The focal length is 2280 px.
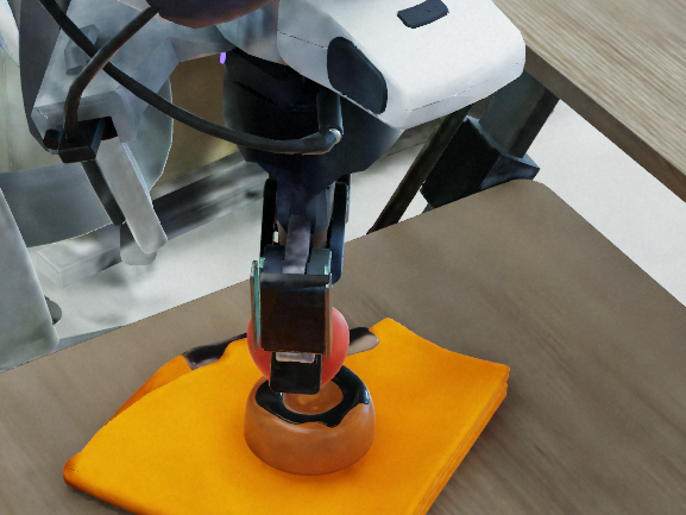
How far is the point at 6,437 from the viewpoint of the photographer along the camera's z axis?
109.0 cm

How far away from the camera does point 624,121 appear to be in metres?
1.082

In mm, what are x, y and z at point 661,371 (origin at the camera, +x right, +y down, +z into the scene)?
(160, 57, 1142)

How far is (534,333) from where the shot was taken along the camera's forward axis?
1.161m

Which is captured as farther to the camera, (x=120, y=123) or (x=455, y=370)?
(x=455, y=370)

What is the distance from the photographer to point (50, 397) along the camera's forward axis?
1113 millimetres

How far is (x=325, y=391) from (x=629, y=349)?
0.590 feet

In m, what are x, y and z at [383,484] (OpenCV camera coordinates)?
(0.019, 0.105, 1.051)

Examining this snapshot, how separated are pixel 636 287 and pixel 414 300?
118 millimetres

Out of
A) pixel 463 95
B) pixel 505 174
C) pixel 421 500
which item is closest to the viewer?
pixel 463 95

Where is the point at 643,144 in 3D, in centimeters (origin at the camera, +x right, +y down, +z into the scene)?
(14.1, -5.3, 107.0)

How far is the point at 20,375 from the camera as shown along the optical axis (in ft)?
3.689

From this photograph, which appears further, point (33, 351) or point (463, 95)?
point (33, 351)

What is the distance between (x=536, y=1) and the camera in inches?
45.80

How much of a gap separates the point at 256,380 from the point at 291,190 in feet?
0.650

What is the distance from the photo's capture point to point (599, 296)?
1.186 m

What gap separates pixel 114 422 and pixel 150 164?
0.807m

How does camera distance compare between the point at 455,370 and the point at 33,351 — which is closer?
the point at 455,370

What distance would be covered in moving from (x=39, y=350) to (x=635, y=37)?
1.834 feet

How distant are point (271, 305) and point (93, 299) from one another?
1.322 m

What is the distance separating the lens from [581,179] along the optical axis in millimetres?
2446

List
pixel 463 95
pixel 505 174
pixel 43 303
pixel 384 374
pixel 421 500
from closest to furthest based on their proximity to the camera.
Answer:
pixel 463 95, pixel 421 500, pixel 384 374, pixel 505 174, pixel 43 303

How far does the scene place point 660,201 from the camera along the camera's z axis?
241.9cm
